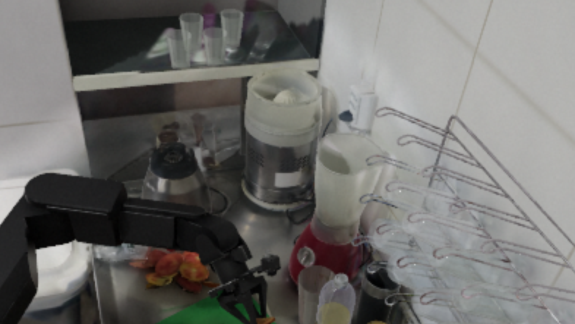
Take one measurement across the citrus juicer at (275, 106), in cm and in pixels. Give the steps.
Physical size ~ 18.9 cm
Opposite edges: (245, 106), (321, 106)
Apparent size = 321 - 245 = 76 px
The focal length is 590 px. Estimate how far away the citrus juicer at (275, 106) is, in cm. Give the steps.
Distance from the camera = focal length * physical size / apparent size = 590 * 18.9 / 76 = 146.7 cm
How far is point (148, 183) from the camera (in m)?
1.48
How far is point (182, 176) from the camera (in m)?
1.45
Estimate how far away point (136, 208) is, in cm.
108.0
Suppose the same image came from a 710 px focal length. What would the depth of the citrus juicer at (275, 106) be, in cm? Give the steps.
Distance from the camera = focal length * physical size / apparent size = 710 * 18.9 / 76 = 176.6 cm
